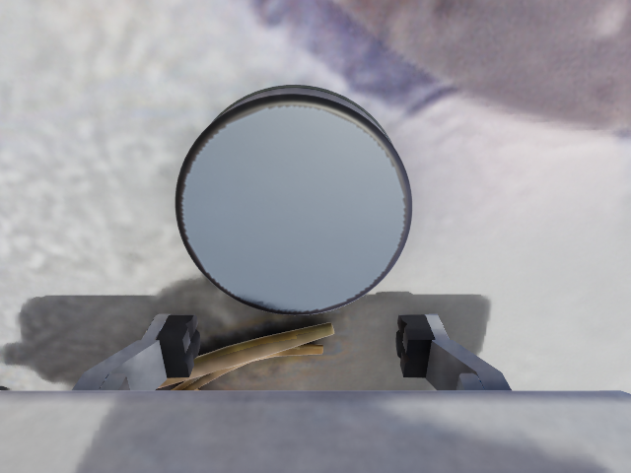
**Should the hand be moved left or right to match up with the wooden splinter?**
Left, that's it.

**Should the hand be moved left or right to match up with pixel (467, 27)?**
Right, that's it.

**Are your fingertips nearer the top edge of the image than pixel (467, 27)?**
No.

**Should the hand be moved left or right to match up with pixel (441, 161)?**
Right, that's it.

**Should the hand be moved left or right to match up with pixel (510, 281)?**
Right, that's it.

